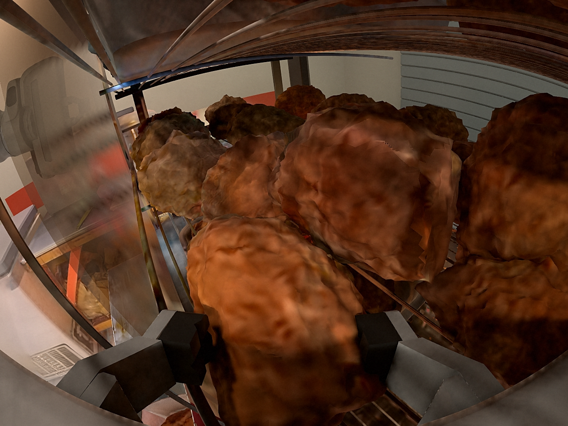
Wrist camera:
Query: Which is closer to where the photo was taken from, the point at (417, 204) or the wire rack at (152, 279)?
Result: the point at (417, 204)
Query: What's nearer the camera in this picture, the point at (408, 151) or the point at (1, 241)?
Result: the point at (408, 151)
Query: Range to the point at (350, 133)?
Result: roughly 2.9 inches
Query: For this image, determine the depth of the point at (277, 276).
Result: roughly 3.0 inches
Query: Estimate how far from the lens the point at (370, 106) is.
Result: roughly 3.2 inches
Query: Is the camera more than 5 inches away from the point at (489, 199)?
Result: no
